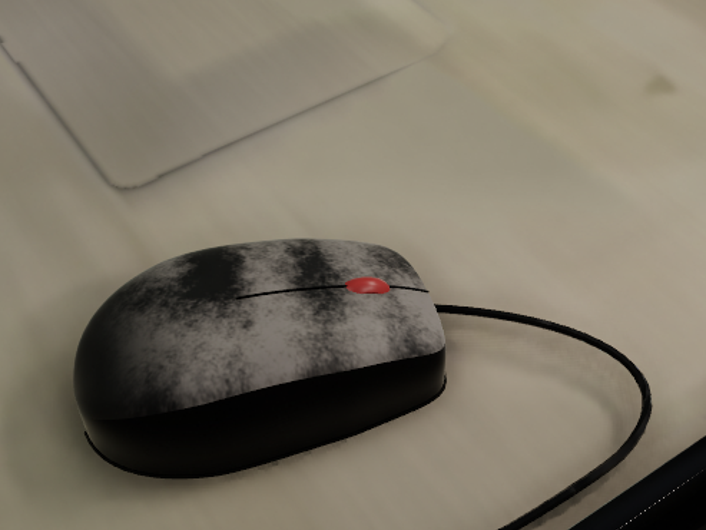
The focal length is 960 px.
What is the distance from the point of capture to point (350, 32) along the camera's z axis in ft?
1.32

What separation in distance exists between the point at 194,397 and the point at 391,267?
0.07m

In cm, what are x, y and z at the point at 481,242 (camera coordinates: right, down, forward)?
(4.3, -0.7, 32.3)

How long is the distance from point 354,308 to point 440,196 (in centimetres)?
8.7

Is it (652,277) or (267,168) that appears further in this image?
(267,168)

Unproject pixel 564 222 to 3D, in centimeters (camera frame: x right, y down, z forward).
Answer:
(7.2, -1.4, 33.0)

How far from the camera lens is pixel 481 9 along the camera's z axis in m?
0.41

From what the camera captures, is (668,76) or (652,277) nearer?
(652,277)

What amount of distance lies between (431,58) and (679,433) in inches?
7.32

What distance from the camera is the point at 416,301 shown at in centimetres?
27.7

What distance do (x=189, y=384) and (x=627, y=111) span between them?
21.1 centimetres

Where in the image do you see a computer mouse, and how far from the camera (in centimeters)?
(163,394), 24.4 centimeters

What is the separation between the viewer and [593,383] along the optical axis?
285 mm

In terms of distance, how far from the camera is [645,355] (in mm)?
292

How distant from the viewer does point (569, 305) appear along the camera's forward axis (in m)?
0.30

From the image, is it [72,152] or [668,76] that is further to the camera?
[668,76]

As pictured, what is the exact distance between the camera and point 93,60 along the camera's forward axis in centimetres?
39.1

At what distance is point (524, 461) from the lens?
267mm
